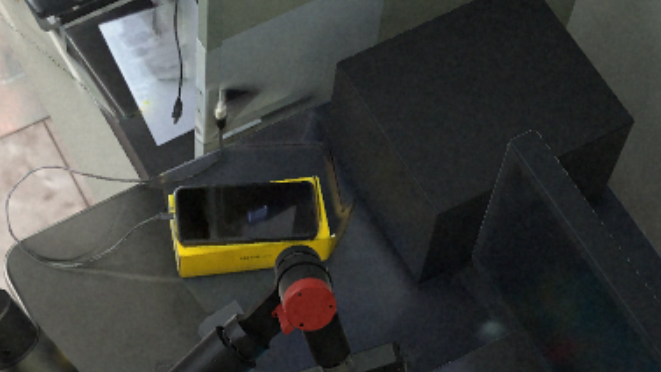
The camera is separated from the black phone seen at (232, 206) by 2.28 meters.
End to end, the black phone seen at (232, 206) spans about 0.20 meters.
